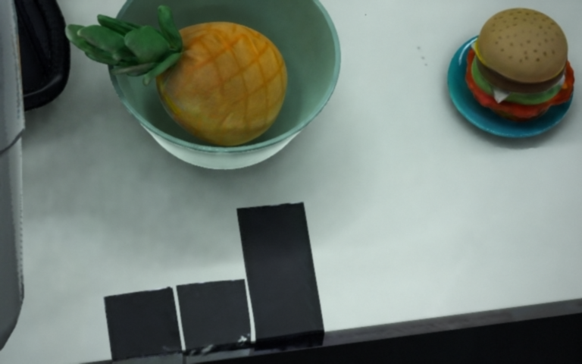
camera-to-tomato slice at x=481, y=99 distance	4 feet.
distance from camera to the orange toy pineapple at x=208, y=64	4 feet.
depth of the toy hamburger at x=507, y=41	4 feet.
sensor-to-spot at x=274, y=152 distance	4 feet.
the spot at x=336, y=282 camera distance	4 feet.
